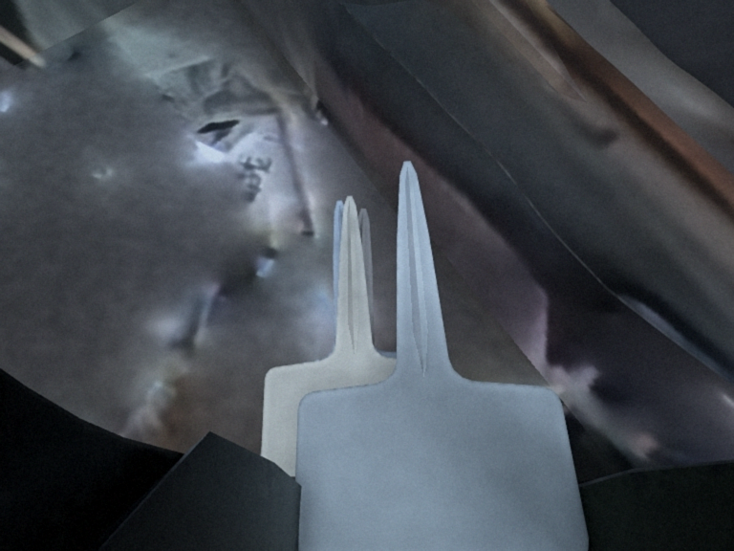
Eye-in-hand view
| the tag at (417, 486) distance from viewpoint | 7 cm. |
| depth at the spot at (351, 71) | 11 cm. |
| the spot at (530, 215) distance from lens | 8 cm. |
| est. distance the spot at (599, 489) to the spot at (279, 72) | 19 cm. |
